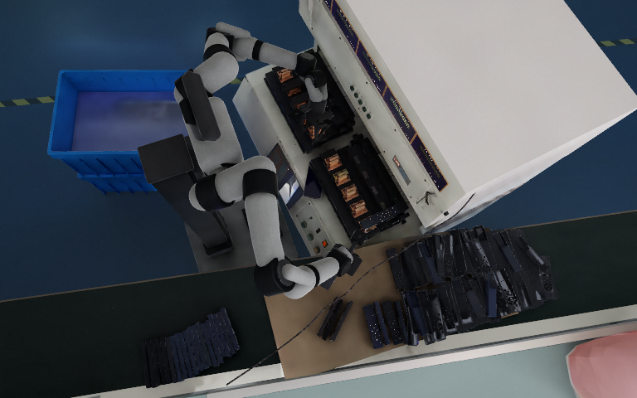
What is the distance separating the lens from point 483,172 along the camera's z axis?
120.5cm

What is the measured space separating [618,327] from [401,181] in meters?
0.74

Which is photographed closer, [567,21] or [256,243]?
[256,243]

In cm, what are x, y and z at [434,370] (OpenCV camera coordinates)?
(29.8, 44.1, 117.8)

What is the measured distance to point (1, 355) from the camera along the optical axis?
1.54 m

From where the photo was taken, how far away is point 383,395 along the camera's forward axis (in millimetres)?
1153

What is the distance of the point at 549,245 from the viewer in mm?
1776

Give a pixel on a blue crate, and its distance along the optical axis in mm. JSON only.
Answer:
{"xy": [63, 128], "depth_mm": 2028}

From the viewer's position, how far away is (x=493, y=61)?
4.290 ft

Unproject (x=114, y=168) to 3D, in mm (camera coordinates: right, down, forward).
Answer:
(-958, -142, 2145)

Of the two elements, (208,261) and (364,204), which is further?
(208,261)

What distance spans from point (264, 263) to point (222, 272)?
664mm

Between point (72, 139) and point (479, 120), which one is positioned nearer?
point (479, 120)

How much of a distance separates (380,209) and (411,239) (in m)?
0.17

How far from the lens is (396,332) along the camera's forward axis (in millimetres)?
1626

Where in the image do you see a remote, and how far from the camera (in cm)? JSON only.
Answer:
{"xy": [423, 251], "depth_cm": 163.8}

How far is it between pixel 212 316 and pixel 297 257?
71.8 centimetres

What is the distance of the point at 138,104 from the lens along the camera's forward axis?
217.7 centimetres

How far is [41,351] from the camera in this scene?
1.55 meters

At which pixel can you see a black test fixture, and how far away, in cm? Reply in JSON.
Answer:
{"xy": [351, 191], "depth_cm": 171.3}
